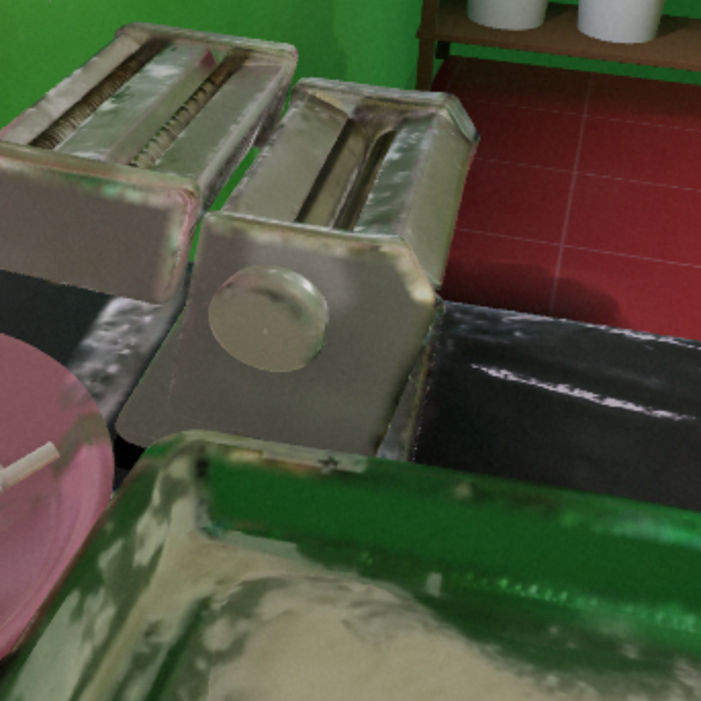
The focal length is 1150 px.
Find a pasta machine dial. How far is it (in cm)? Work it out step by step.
Position in the image: (256, 303)
Edge pixels: (208, 318), (329, 318)
Size in the image = 329 - 208 = 121 px
True size ≈ 4.3 cm
Distance from the camera = focal length * true size / size in the image = 1150 * 4.3 / 121 = 40.9 cm
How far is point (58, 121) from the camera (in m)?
0.484
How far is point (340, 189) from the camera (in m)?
0.500
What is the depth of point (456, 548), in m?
0.425
